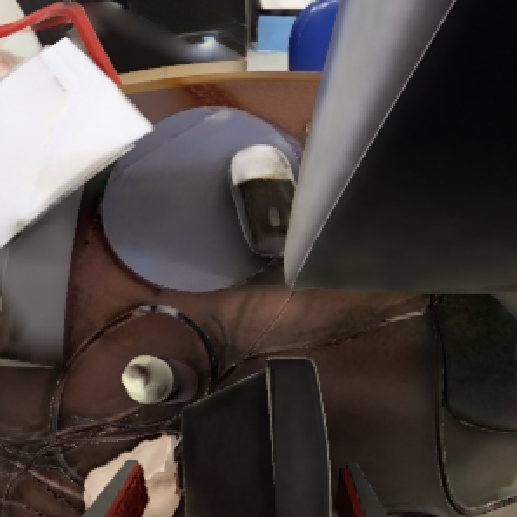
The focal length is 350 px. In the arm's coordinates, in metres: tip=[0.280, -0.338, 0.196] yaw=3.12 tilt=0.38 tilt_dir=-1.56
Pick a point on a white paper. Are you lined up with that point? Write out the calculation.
White paper: at (70, 136)
Where the gripper would land: (255, 433)
Error right in the image ≈ -0.150 m
Error up in the image ≈ 0.228 m
Image right, in the arm's axes = (cos(yaw), sin(yaw)) = (cos(3.12), sin(3.12)) = (-1.000, 0.022)
Image up, in the arm's axes = (-sin(yaw), cos(yaw)) = (-0.022, -1.000)
Move = error right × image right + error up × image up = -0.150 × (-1.000, 0.022) + 0.228 × (-0.022, -1.000) = (0.145, -0.231) m
New position = tip + move = (0.280, -0.338) + (0.145, -0.231) = (0.425, -0.569) m
Length of the move = √(0.145² + (-0.231)²) = 0.273 m
Lined up (within 0.02 m)? 0.273 ≥ 0.02, so no
